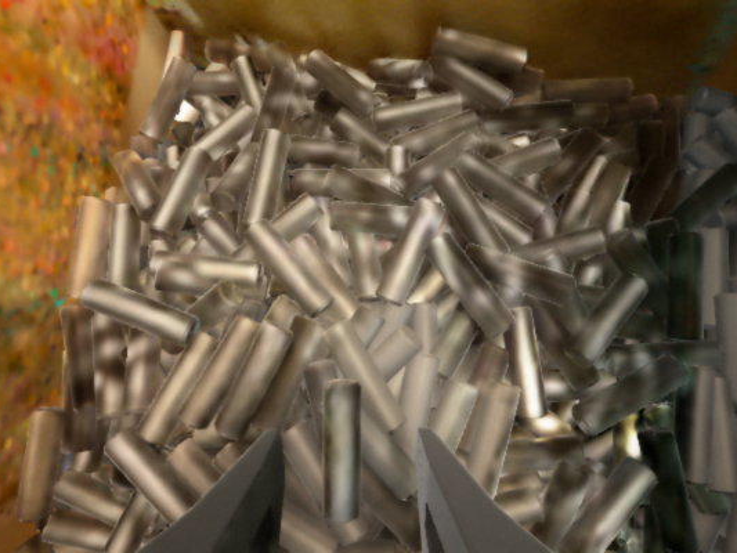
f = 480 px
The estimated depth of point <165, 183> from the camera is 16.7 centimeters.
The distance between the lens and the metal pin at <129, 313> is 13.6 centimeters.
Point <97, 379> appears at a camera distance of 14.5 centimeters.
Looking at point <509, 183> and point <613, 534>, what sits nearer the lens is point <613, 534>.
